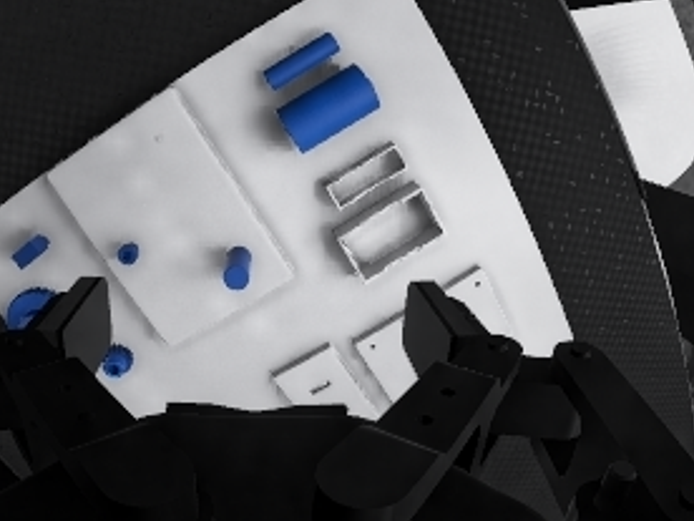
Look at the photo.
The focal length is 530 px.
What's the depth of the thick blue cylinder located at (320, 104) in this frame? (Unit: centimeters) 31.4 centimetres.
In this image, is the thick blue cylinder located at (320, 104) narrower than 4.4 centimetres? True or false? True.
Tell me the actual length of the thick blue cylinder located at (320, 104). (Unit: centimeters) 6.0 centimetres.
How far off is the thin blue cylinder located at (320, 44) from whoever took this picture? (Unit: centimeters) 32.2 centimetres.
